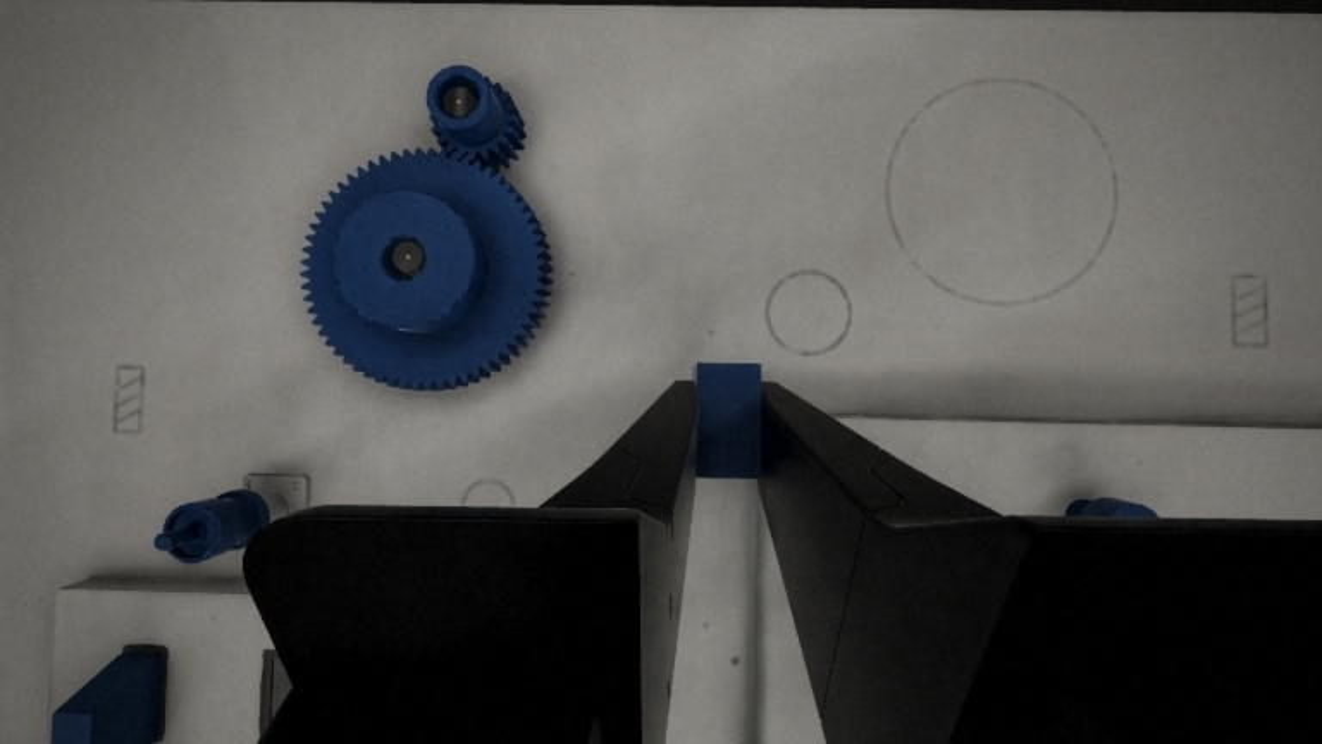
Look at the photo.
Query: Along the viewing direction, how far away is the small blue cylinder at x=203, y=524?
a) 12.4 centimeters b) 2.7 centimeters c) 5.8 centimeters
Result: a)
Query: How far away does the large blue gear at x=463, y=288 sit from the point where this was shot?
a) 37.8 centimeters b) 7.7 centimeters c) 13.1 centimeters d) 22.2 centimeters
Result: c)
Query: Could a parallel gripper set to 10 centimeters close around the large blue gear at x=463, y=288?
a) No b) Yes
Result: b)
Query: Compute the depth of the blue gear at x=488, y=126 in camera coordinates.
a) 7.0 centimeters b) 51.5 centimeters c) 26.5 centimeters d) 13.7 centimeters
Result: d)
